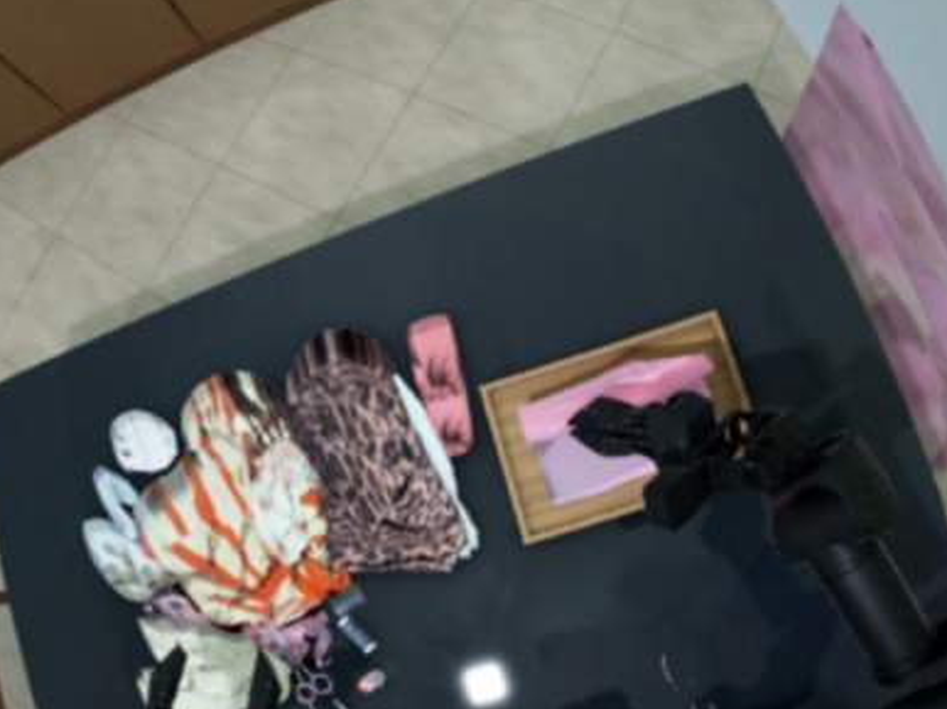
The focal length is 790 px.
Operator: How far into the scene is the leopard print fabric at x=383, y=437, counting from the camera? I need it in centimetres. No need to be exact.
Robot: 105 cm
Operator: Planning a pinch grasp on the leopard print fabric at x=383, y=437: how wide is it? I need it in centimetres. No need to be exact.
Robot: 16 cm
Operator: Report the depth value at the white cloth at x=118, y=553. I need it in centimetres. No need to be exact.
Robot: 111 cm
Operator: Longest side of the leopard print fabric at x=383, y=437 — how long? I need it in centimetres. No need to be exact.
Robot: 35 cm
